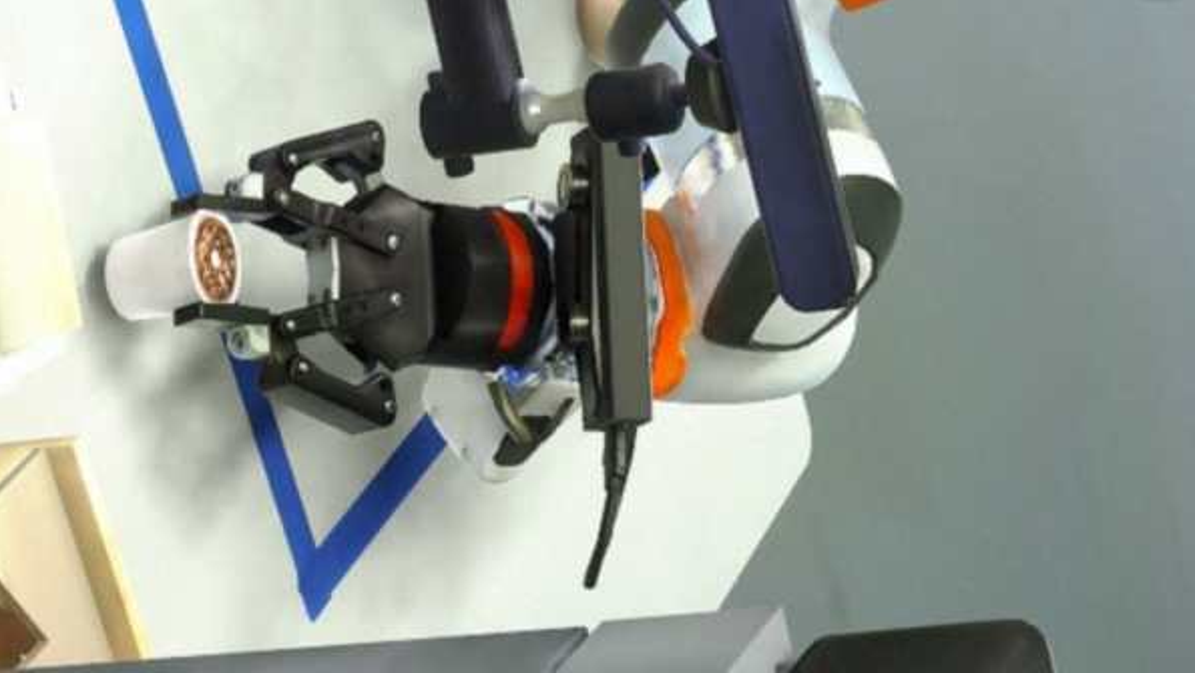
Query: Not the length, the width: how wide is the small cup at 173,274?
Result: 0.04 metres
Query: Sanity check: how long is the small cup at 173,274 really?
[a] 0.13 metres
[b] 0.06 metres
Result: b
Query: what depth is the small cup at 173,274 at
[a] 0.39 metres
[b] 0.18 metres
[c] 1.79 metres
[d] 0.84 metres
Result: c
